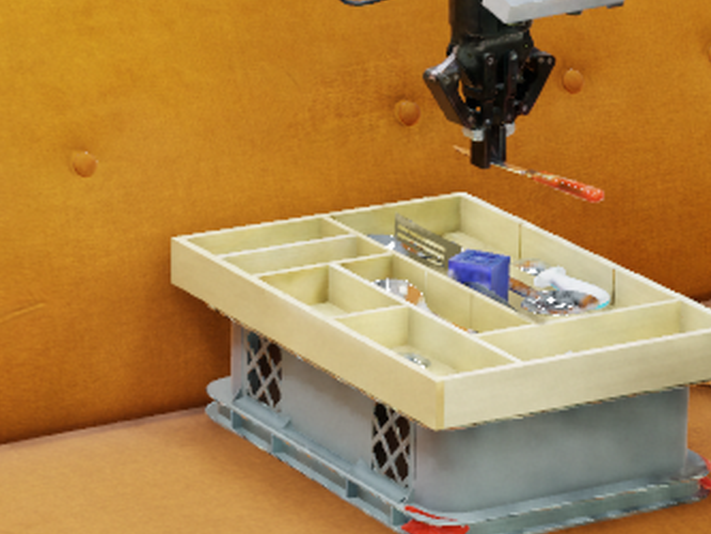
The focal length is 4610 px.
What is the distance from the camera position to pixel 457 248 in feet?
13.120

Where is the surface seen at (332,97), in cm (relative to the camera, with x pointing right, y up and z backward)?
(-2.1, 15.4, -417.9)

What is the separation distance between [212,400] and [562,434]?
441 mm

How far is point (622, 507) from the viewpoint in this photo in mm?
3842

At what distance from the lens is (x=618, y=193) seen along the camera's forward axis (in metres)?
4.312

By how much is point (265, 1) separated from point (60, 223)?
1.013 ft

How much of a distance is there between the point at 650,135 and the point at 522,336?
568 mm

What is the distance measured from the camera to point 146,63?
4100 mm

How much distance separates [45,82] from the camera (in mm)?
4043

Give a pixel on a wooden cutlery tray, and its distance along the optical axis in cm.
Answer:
[349, 428], 386.6 cm

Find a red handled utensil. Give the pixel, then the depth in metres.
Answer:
(541, 178), 4.030 metres

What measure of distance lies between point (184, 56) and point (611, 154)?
441 mm

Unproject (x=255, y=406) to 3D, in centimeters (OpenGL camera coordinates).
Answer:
(-8.7, -12.1, -399.6)

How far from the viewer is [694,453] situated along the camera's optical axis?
3913mm

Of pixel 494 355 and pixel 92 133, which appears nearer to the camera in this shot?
pixel 494 355

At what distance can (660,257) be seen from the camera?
14.265ft

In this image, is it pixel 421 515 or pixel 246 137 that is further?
pixel 246 137

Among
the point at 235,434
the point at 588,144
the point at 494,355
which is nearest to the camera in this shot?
the point at 494,355

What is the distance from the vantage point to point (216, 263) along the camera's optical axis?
397.2 cm
